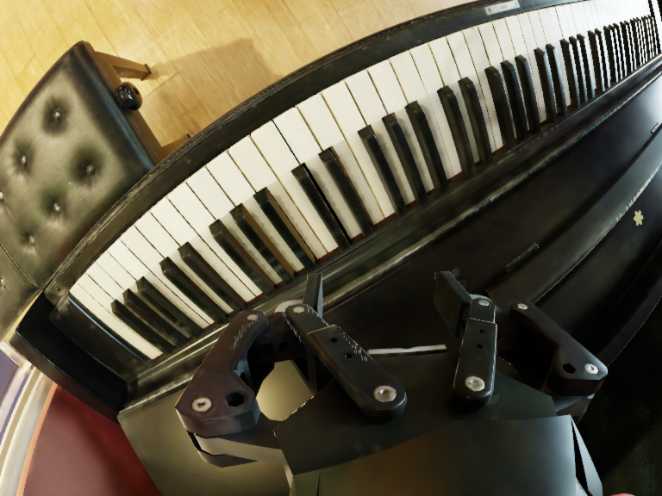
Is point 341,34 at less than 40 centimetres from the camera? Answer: No
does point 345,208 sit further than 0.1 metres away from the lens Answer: Yes
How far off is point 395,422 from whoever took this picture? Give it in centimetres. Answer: 6.5 centimetres
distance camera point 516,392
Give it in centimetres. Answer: 6.9 centimetres
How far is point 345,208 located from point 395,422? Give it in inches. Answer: 9.4 inches
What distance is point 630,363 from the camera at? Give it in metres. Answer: 0.169 metres
